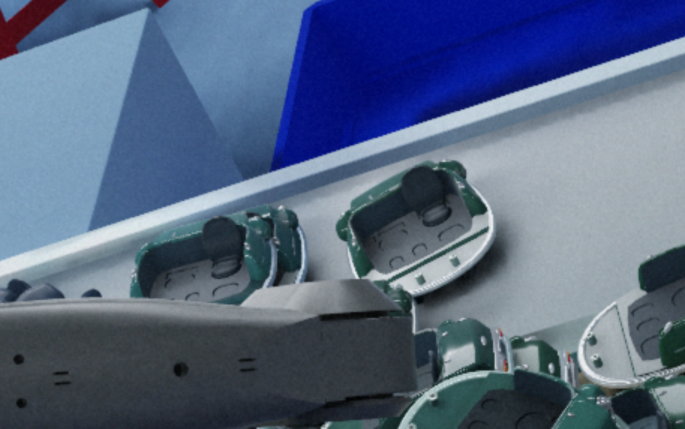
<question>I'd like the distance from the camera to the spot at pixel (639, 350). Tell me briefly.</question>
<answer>Maybe 10 ft.</answer>
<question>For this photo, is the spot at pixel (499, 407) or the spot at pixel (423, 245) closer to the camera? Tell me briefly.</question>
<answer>The spot at pixel (499, 407), it seems.</answer>
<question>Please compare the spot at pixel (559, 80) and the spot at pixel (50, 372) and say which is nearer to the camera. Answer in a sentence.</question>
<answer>The spot at pixel (50, 372) sits closer.</answer>
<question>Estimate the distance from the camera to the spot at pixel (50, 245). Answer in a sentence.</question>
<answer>Its depth is about 12 ft.</answer>
